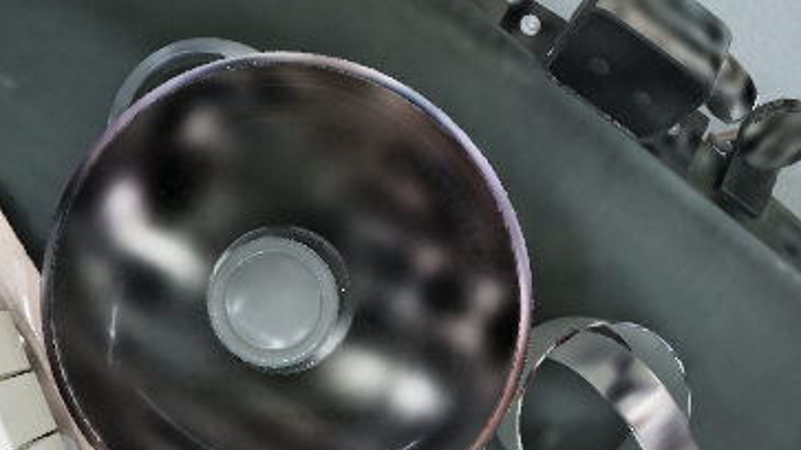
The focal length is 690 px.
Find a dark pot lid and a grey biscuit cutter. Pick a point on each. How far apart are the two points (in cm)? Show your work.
Dark pot lid: pixel (248, 327), depth ≈ 13.6 cm
Grey biscuit cutter: pixel (669, 444), depth ≈ 14.8 cm
Offset across the image ≈ 10.3 cm
Depth offset = 14.8 − 13.6 = 1.2 cm
Total distance = √(offset across the image² + depth offset²) = √(10.3² + 1.2²) = 10.4 cm
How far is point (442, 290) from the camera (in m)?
0.155
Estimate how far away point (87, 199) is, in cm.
15.7
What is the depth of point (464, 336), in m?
0.154
